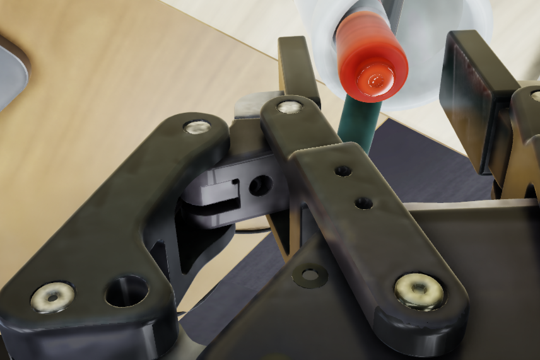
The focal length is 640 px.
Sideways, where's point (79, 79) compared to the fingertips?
Left: 14.8cm.
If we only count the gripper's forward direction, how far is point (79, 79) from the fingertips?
23.7cm.
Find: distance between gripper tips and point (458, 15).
5.7cm.
